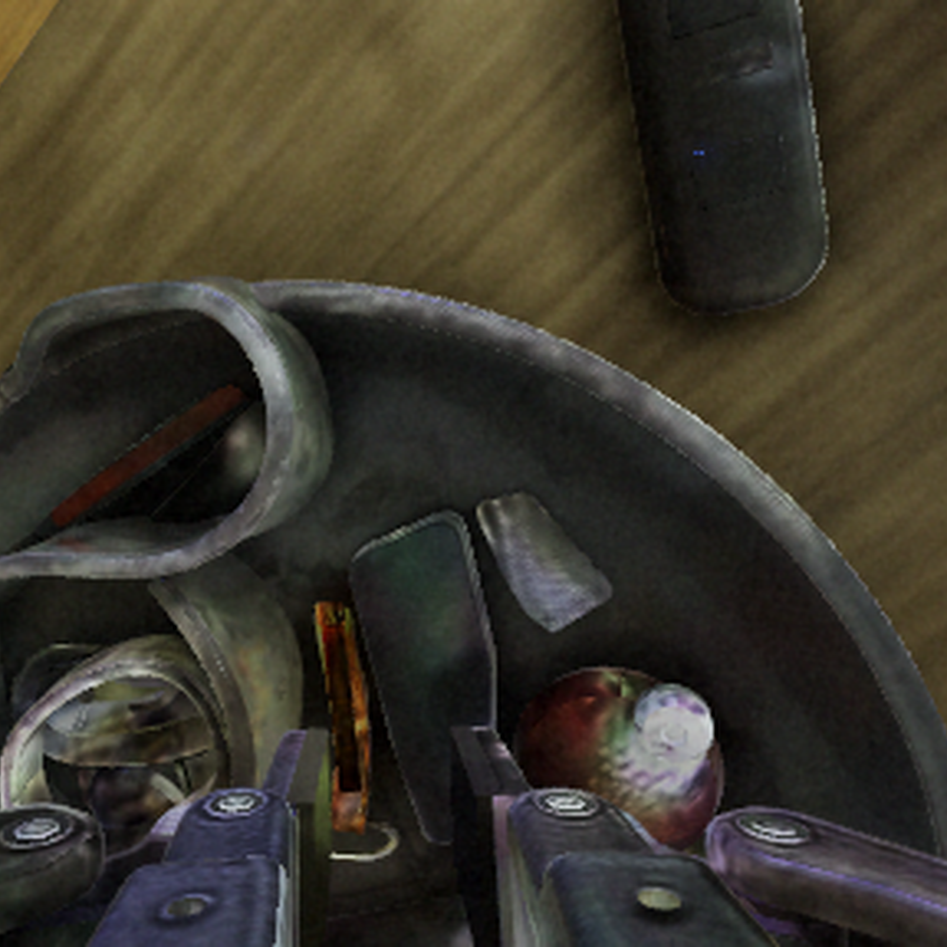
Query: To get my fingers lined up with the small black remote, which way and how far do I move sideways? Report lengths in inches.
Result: 2.7in right
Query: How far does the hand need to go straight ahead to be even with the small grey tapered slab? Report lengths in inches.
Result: about 2.0in
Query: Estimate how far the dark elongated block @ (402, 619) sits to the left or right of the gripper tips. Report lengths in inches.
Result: 0.2in right
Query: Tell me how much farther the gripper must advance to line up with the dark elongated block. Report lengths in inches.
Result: about 2.1in
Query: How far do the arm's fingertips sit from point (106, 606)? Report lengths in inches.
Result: about 4.7in
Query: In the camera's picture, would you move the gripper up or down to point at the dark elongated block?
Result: up
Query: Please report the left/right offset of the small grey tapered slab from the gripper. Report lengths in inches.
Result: 1.4in right
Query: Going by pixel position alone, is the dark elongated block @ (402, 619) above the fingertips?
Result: yes
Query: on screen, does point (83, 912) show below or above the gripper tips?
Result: below
